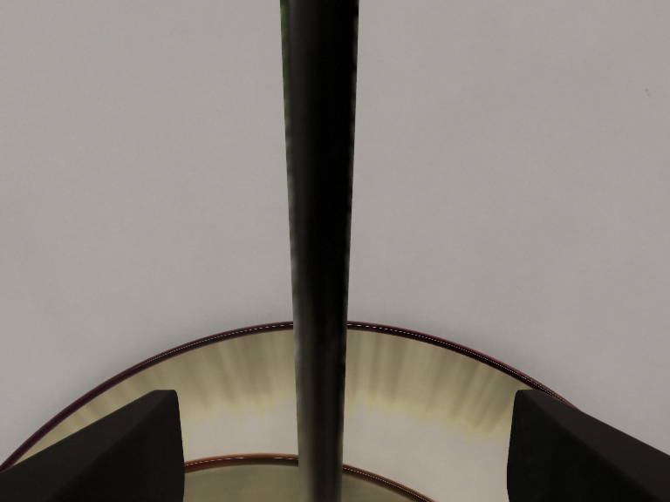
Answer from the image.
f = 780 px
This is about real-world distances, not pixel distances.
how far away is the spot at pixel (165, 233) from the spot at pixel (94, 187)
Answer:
I get 2.6 centimetres.
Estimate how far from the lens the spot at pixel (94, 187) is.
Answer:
Maybe 23.1 centimetres.
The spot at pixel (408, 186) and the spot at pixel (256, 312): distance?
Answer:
Looks like 5.8 centimetres.
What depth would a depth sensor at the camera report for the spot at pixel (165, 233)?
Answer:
22.5 centimetres.
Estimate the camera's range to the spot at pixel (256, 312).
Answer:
I'd say 21.6 centimetres.
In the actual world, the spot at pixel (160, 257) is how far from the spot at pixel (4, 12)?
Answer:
They're about 10.3 centimetres apart.
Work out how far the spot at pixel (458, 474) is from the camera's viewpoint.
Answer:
The camera is 18.5 centimetres from the spot at pixel (458, 474).
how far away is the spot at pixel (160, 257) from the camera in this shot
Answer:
Somewhere near 22.2 centimetres.
